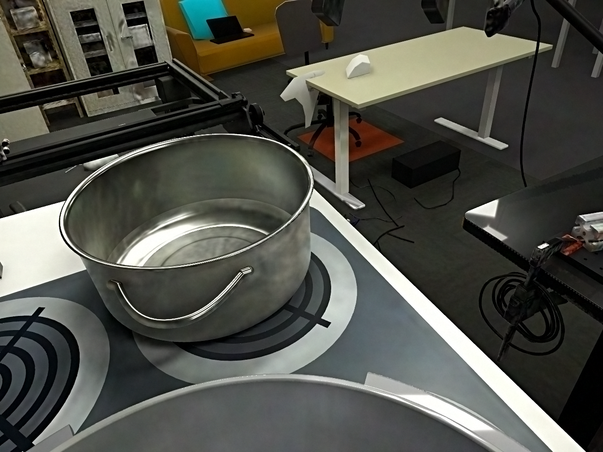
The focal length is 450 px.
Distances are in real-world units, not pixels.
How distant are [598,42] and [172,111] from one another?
929 mm

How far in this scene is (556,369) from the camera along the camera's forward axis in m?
1.77

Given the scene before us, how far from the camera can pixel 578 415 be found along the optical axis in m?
0.79

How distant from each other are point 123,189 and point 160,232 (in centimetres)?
3.8

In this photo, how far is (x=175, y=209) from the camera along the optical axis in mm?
284

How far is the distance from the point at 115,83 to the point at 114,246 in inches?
21.75

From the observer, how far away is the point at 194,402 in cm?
9.2

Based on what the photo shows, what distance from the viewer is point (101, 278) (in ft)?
0.62

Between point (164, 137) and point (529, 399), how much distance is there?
401 mm

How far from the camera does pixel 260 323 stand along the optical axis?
0.714 feet

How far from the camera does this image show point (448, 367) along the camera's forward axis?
191 millimetres

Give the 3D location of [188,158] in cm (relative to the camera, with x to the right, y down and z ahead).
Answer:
(-6.8, -4.1, 27.0)

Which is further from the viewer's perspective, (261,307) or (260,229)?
(260,229)

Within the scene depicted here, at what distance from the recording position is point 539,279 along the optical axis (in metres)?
0.70

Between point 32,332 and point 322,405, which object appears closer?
point 322,405

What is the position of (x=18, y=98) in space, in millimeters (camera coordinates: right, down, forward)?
(-414, -187, 655)

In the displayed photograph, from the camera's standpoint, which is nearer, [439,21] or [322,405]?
[322,405]
